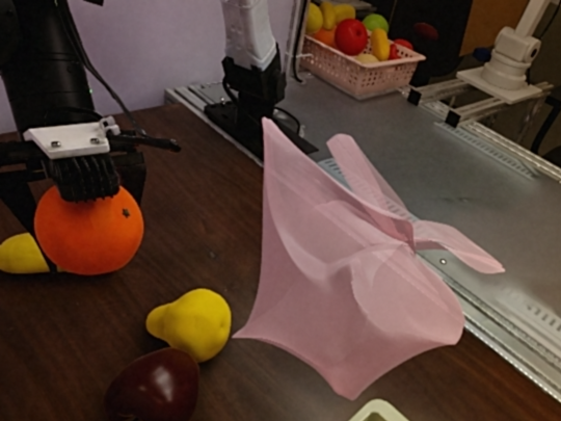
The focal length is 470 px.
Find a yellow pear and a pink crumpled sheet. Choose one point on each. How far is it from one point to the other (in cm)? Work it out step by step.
Yellow pear: pixel (205, 321), depth ~ 43.8 cm
Pink crumpled sheet: pixel (383, 309), depth ~ 40.3 cm
Gap in the image plane ~ 16.2 cm
Depth gap = 43.8 - 40.3 = 3.5 cm
Distance = sqrt(gap in the image plane**2 + depth gap**2) = sqrt(16.2**2 + 3.5**2) = 16.6 cm
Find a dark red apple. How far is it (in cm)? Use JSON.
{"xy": [164, 399], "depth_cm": 36.9}
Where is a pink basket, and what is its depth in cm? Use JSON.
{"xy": [328, 49], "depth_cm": 105.2}
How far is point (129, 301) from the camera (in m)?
0.510
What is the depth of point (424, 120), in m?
1.049
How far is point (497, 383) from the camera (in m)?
0.538
